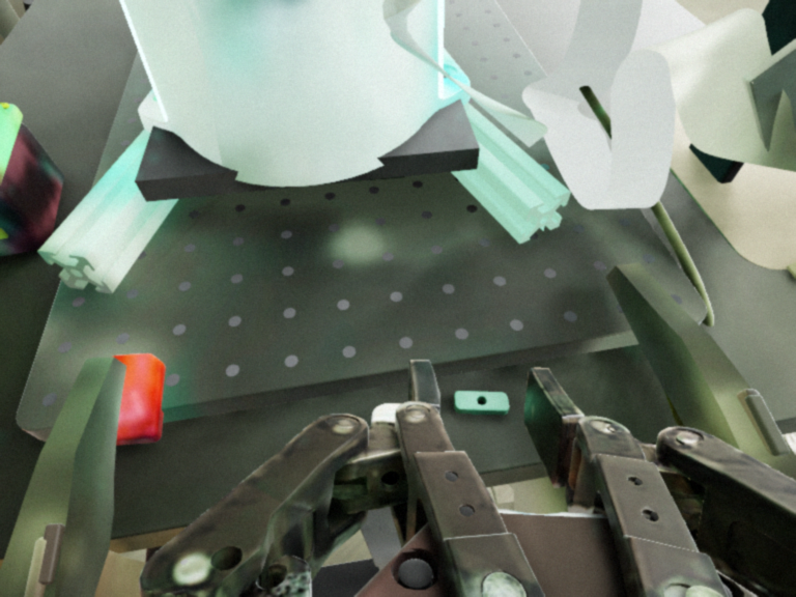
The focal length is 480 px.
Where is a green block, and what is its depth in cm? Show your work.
Pixel: (464, 402)
Opposite edges: (454, 402), (508, 403)
Span in pixels = sqrt((508 - 454)^2 + (403 - 402)^2) = 54 px
Actual span: about 2.3 cm
Distance from the camera = focal length * actual span / span in pixels = 480 * 2.3 / 54 = 20.4 cm
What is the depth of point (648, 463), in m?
0.097
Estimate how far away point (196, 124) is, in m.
0.231
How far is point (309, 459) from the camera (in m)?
0.104
